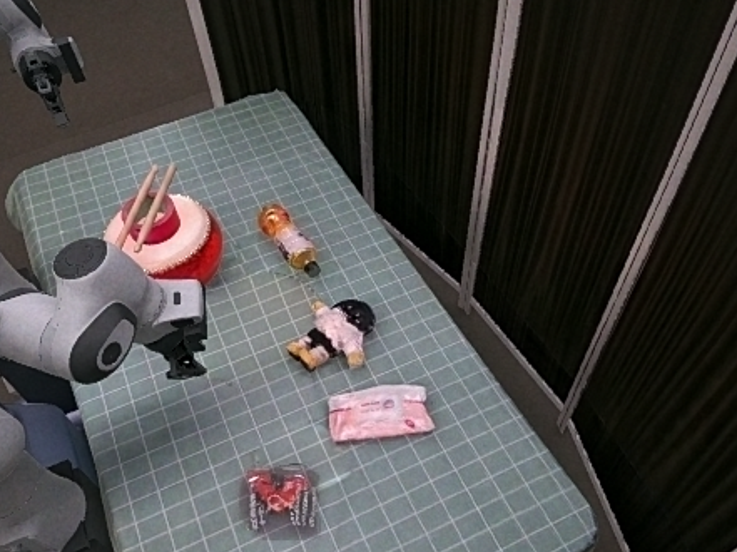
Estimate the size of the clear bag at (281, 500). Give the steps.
True span ≈ 13.5 cm
Endpoints: (237, 500), (317, 500)
Apparent span = 317 - 237 = 80 px
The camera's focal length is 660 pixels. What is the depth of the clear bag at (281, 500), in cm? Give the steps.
Depth = focal length × true span / apparent span = 660 × 13.5 / 80 = 111.4 cm
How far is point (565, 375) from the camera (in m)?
1.853
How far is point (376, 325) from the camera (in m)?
1.343
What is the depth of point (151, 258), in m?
1.292
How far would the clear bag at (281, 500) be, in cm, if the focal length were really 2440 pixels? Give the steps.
Depth = focal length × true span / apparent span = 2440 × 13.5 / 80 = 411.8 cm
